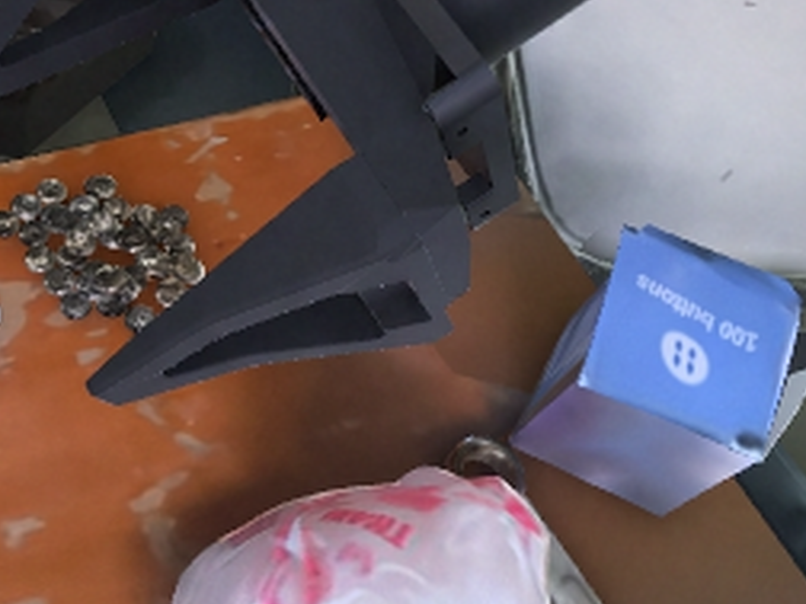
1. How wide do my fingers need to spread to hold the blue cardboard box @ (666, 349) in inches?
About 3.8 in.
2. From this vantage point, how far off is the blue cardboard box @ (666, 349) in inches?
About 15.0 in.
